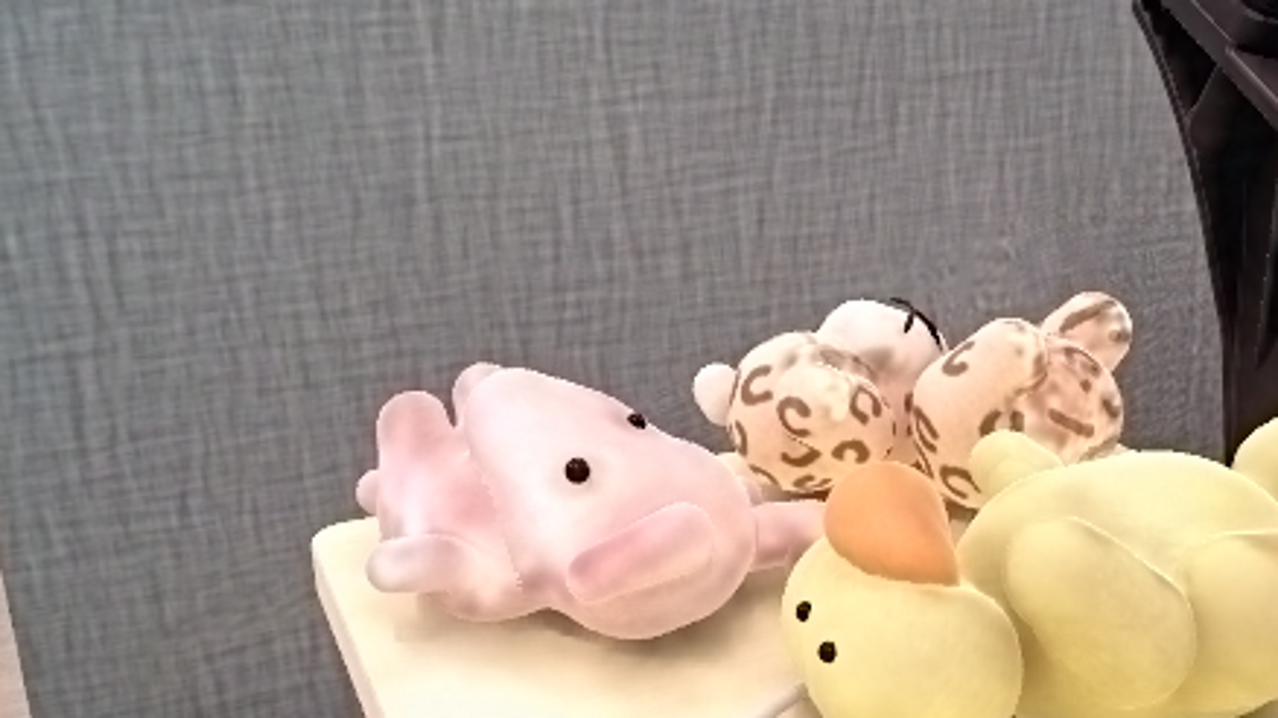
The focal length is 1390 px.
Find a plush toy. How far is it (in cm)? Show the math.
Location: (482, 515)
Edges: (379, 458), (751, 571)
Apparent size = sqrt((751 - 379)^2 + (571 - 458)^2) = 389 px
Physical size: about 5.9 cm
Depth = focal length * physical size / apparent size = 1390 * 5.9 / 389 = 21.1 cm
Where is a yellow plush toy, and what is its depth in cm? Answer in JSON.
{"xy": [1101, 558], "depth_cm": 14.5}
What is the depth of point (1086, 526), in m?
0.15
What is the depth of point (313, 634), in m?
0.37
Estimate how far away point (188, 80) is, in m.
0.33
